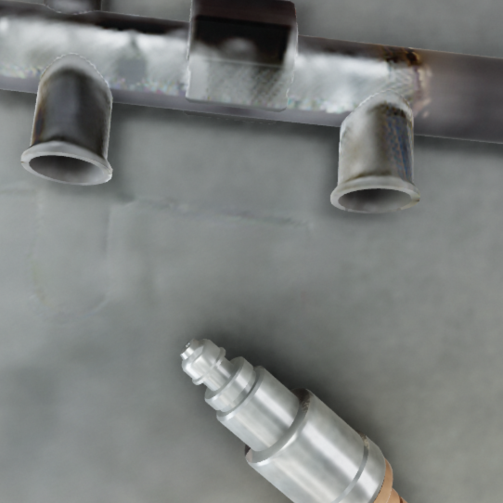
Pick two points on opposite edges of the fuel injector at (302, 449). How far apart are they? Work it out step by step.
Actual size ≈ 2.3 cm
Opposite edges: (264, 477), (343, 420)
Apparent size = √((343 − 264)² + (477 − 420)²) = 97 px
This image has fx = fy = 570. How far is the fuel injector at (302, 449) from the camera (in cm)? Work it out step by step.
Depth = focal length × actual size / apparent size = 570 × 2.3 / 97 = 13.5 cm
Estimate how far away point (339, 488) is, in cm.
12.7
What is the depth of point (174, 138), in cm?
13.5
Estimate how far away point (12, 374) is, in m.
0.143
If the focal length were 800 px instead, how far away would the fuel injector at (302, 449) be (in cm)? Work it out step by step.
Depth = focal length × actual size / apparent size = 800 × 2.3 / 97 = 19.0 cm
